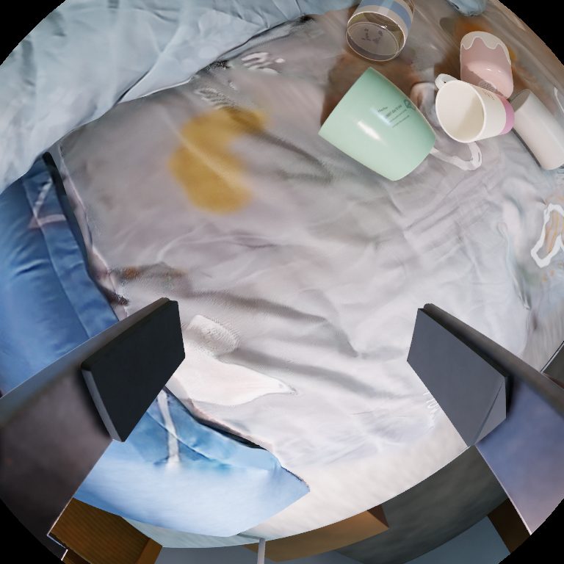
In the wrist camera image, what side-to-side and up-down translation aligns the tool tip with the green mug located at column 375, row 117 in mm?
Right by 66mm; up by 127mm.
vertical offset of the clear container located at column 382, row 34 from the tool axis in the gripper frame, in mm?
Up by 274mm.
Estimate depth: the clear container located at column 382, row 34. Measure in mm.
161mm.
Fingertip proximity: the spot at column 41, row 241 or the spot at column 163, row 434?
The spot at column 163, row 434.
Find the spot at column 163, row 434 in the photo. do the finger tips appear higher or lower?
Higher.
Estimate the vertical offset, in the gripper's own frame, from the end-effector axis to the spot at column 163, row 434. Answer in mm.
Down by 179mm.
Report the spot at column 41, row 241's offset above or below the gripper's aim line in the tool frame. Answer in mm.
Up by 38mm.
